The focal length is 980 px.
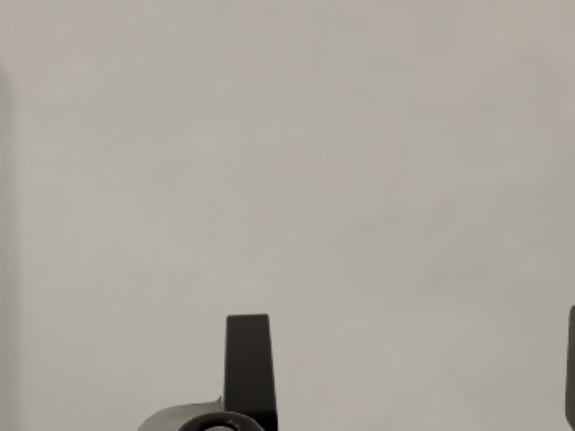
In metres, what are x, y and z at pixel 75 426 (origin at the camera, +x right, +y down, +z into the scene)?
(-0.076, 0.075, 0.348)

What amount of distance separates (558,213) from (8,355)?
0.616ft

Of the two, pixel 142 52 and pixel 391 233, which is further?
pixel 391 233

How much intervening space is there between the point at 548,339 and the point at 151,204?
0.143 meters

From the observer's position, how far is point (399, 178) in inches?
12.18

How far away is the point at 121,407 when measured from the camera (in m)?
0.345

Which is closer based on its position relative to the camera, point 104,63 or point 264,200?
point 104,63

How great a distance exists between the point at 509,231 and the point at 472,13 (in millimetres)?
74

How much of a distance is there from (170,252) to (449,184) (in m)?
0.091

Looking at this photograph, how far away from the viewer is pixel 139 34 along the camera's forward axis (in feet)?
0.927

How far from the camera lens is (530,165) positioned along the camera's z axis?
310mm

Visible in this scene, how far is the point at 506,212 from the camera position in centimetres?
31.7

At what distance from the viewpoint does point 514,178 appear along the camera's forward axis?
12.27 inches

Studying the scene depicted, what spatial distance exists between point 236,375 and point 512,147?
0.187 m

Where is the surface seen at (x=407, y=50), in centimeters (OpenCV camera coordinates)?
(3.5, -4.8, 29.0)

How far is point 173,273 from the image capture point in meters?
0.321

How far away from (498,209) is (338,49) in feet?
0.247

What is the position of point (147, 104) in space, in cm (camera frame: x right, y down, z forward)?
(-4.2, -3.3, 29.3)

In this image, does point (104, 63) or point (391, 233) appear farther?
point (391, 233)

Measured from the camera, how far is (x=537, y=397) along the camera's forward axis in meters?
0.353

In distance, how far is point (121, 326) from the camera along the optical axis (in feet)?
1.081
